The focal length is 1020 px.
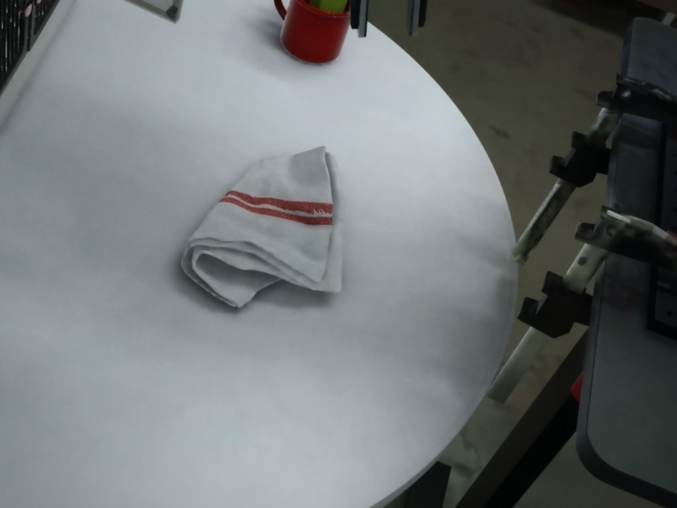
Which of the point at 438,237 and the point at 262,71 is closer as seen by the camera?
the point at 438,237

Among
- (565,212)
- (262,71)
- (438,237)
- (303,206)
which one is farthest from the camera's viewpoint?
(565,212)

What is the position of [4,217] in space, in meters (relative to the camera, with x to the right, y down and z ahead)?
(-0.323, -0.036, 0.985)

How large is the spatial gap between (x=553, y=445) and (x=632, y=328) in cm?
33.1

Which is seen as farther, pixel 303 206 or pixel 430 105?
pixel 430 105

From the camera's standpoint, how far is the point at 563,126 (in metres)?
2.602

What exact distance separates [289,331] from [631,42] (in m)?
0.471

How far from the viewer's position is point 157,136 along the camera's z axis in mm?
1115

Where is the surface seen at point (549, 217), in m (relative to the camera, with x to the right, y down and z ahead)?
(0.218, -0.038, 1.053)

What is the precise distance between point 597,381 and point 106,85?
0.671 m

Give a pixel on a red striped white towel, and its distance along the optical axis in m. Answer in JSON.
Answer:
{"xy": [235, 238], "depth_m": 0.990}

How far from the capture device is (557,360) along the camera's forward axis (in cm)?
206.1

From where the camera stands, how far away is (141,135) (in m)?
1.109

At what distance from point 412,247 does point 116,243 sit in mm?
319

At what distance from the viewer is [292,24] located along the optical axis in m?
1.244

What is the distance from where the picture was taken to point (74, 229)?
0.998 m

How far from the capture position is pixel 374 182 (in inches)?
45.68

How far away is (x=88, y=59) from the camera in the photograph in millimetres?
1167
